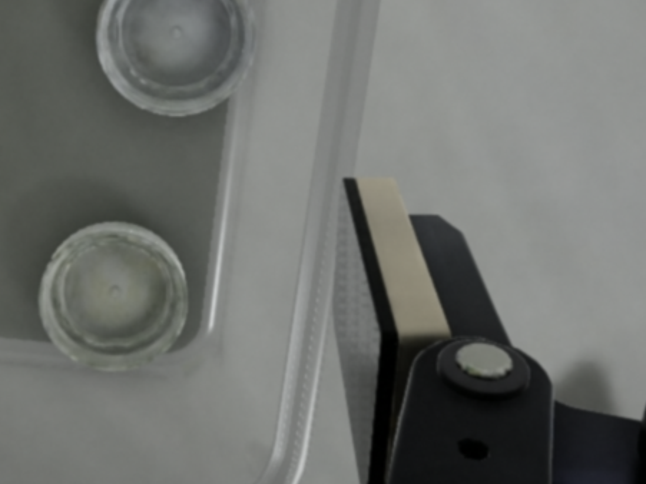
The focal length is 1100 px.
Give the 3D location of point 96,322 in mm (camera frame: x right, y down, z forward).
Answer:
(-50, 18, 242)

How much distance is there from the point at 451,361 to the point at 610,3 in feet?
0.540

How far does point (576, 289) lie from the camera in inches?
10.18

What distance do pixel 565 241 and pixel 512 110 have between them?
0.033 m

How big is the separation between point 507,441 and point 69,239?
161 mm

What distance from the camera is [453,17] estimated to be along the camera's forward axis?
0.773 ft

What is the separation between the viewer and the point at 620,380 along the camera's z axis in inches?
10.51

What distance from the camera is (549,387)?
0.094m

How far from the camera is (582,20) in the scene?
240 millimetres

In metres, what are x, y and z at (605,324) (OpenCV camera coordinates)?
(0.064, 0.018, 0.262)

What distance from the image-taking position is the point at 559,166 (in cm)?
24.9

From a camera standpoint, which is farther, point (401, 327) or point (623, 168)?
point (623, 168)

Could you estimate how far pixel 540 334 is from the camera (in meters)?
0.261

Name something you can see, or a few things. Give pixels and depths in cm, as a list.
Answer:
- clear cap (118,272): 23.9 cm

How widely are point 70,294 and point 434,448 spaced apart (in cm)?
16.6

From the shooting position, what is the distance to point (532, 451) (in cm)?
8.7
